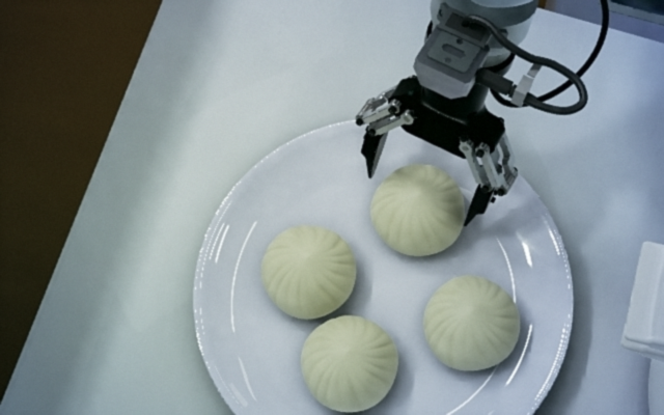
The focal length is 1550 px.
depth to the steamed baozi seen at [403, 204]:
1.3m
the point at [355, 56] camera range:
1.4m
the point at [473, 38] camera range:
1.1m
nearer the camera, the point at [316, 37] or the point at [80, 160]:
the point at [316, 37]
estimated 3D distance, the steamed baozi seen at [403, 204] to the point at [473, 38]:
0.2m
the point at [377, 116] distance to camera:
1.2m
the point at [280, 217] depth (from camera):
1.3m
